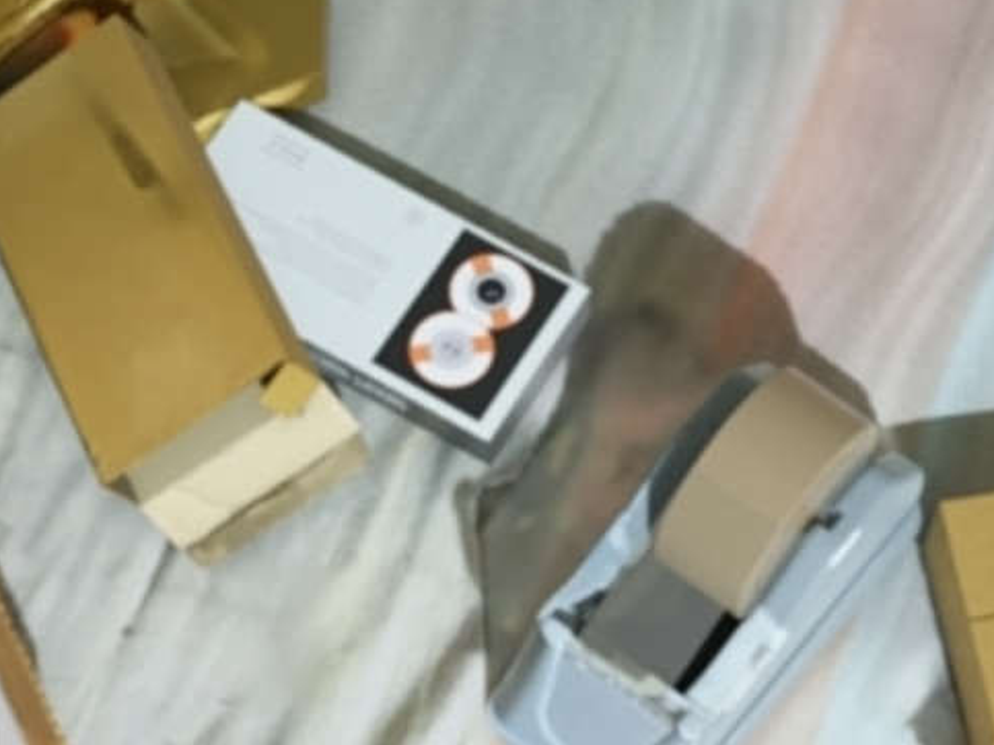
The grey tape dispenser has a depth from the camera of 110.2cm.
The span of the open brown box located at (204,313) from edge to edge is 10.9cm.
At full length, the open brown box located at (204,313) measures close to 25.0cm.
